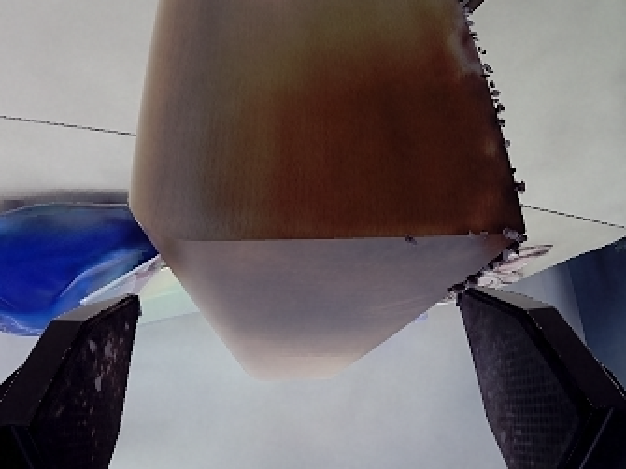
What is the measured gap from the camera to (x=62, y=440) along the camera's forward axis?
0.06m

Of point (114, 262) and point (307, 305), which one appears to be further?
point (114, 262)

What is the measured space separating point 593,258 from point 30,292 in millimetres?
1613

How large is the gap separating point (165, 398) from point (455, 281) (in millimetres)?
673

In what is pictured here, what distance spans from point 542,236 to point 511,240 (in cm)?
69.1

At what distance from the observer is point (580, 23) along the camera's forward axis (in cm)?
24.5

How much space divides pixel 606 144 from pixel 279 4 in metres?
0.46

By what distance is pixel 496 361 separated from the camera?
87 millimetres

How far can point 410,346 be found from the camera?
0.90m

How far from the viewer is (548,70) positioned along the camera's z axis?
0.29 m

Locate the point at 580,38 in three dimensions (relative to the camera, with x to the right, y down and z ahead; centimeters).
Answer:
(16.9, -11.9, 25.8)

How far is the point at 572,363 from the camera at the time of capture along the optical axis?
6.5cm

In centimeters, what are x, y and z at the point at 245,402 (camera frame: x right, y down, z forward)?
(-9.7, 25.1, 69.6)

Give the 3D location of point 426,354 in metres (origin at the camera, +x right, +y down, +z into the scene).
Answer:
(0.222, 0.231, 0.916)

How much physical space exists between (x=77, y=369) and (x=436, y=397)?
0.92 m

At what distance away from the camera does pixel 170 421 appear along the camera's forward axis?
62.7 centimetres

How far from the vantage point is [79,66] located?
231 millimetres

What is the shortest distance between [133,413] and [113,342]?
0.60 m

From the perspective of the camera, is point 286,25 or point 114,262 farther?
point 114,262

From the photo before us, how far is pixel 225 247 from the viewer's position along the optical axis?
2.9cm
